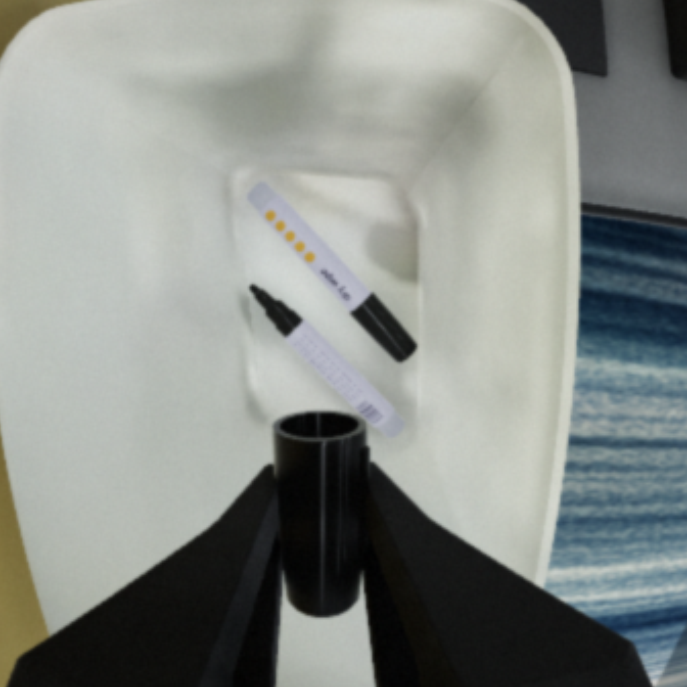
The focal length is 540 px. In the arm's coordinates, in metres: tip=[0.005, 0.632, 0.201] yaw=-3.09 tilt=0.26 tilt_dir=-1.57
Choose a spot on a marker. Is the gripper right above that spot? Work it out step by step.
Marker: pixel (348, 375)
Where the gripper would land: (312, 337)
Error right in the image ≈ 0.020 m
Error up in the image ≈ -0.022 m
Image right, in the arm's axes = (cos(yaw), sin(yaw)) = (cos(-3.09), sin(-3.09)) = (-0.999, -0.052)
Image up, in the arm's axes = (-sin(yaw), cos(yaw)) = (0.052, -0.999)
Move = error right · image right + error up · image up = 0.020 · (-0.999, -0.052) + (-0.022) · (0.052, -0.999) = (-0.021, 0.021) m
Goal = tip + move = (0.005, 0.632) + (-0.021, 0.021) = (-0.016, 0.653) m
Distance to move = √((-0.021)² + 0.021²) = 0.030 m
Lined up (within 0.02 m)? 0.030 ≥ 0.02, so no
